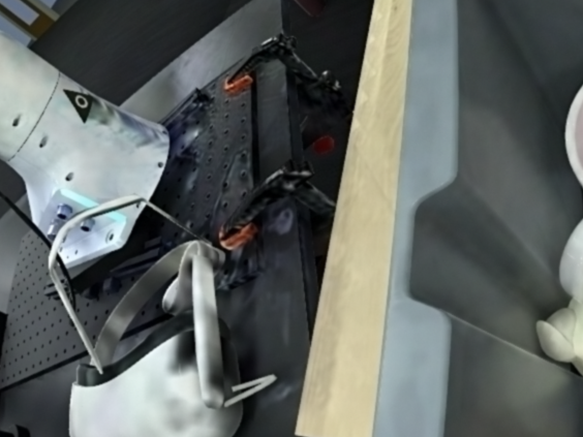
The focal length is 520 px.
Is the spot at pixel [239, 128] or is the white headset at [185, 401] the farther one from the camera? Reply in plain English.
Depth comparison of the spot at pixel [239, 128] and the white headset at [185, 401]: the farther is the spot at pixel [239, 128].
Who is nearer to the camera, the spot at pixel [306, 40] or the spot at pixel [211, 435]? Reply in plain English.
In the depth comparison of the spot at pixel [306, 40] and the spot at pixel [211, 435], the closer one is the spot at pixel [211, 435].
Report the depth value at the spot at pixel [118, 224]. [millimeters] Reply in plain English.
The spot at pixel [118, 224] is at a depth of 529 mm.
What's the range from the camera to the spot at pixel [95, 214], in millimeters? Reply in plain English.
The estimated depth of the spot at pixel [95, 214] from the camera is 372 mm.
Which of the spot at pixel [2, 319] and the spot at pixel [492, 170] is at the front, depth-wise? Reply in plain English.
In the depth comparison of the spot at pixel [2, 319] and the spot at pixel [492, 170], the closer one is the spot at pixel [492, 170].
